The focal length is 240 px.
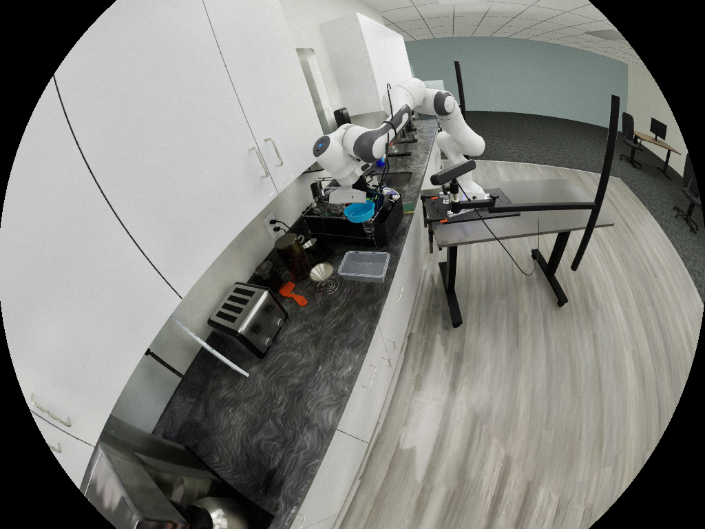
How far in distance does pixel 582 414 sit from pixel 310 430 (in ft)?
5.25

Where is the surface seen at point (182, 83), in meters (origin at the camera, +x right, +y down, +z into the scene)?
(-0.412, -0.440, 0.372)

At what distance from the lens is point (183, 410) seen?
68.7 cm

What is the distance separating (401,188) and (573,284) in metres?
1.70

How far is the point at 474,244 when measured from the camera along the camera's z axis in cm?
210.3

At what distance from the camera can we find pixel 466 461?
36.44 inches

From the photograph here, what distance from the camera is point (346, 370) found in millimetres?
746

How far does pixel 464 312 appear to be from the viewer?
1.64 metres

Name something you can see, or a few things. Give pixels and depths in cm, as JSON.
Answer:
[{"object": "dark brown canister", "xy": [297, 266], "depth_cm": 106.3}, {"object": "black dish rack", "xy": [385, 228], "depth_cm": 104.9}, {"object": "blue toy pan", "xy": [356, 213], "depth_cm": 93.0}, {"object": "toaster", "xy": [246, 329], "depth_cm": 75.4}]

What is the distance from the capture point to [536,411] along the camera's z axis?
3.188ft

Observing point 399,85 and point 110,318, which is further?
point 399,85

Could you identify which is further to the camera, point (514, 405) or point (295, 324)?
point (514, 405)

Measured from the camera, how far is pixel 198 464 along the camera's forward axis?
1.655 feet

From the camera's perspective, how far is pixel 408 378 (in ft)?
4.63

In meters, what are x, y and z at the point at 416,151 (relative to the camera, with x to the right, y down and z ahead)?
(0.586, -1.025, 2.010)

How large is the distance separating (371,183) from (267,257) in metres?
0.64

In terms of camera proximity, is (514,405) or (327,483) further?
(514,405)

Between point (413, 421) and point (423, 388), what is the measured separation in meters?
0.22
